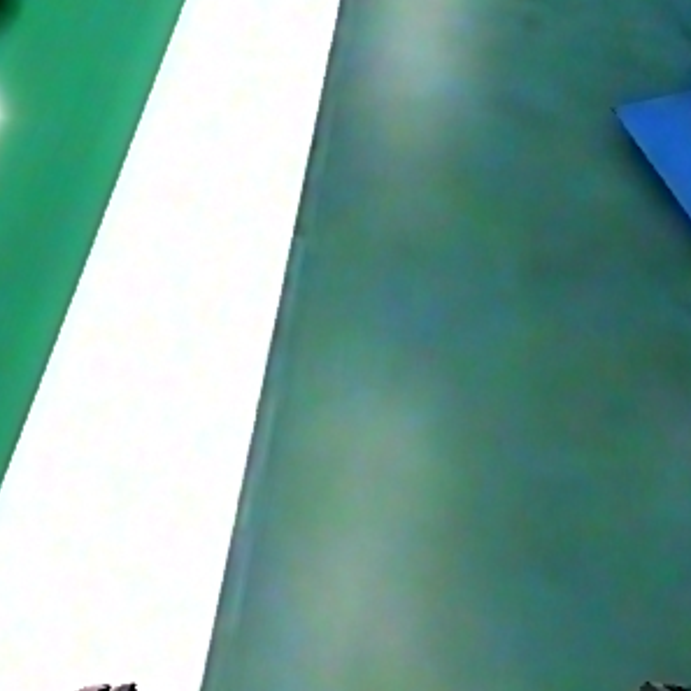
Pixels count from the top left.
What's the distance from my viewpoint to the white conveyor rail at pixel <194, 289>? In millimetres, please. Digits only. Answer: 194
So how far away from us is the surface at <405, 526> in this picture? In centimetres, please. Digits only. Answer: 17.5
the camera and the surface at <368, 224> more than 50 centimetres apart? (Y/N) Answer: N
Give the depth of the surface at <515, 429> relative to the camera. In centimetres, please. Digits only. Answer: 18.7
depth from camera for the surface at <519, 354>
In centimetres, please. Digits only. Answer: 19.6
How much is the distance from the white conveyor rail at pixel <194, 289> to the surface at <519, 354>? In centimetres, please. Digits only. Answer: 6.8
